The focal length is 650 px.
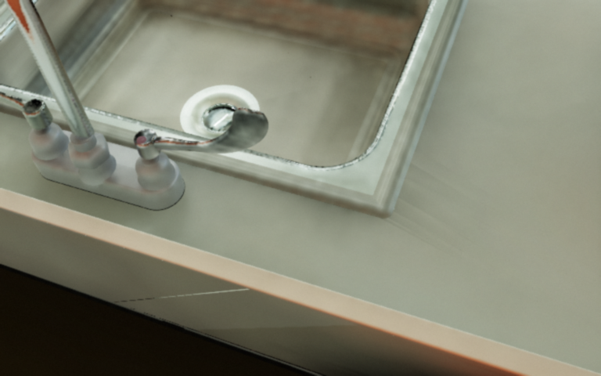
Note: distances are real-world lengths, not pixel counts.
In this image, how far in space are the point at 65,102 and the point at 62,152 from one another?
0.09 m

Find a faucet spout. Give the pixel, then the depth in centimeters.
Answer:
(20, 14), 40.8 centimeters

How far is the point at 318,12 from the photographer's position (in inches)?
31.75

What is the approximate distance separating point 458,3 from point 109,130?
36.8 cm

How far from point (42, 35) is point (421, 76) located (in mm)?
335

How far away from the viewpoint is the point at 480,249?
498 mm

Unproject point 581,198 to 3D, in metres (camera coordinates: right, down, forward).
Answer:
(0.224, 0.008, 0.519)

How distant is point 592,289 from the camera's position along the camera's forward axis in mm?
473

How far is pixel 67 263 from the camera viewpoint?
18.03 inches

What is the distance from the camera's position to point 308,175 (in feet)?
1.79

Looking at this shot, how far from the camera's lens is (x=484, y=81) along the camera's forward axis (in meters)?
0.60

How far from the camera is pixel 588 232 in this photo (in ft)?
1.64

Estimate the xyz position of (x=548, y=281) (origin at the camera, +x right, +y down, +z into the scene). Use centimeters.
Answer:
(18.3, 6.9, 47.8)

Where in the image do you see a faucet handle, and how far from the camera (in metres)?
(44, 118), 0.526 metres

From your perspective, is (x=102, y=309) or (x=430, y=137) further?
(x=430, y=137)

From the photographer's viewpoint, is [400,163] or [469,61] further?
[469,61]

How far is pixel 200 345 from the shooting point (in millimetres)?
486

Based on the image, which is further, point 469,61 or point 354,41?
point 354,41

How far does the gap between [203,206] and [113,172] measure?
0.259ft
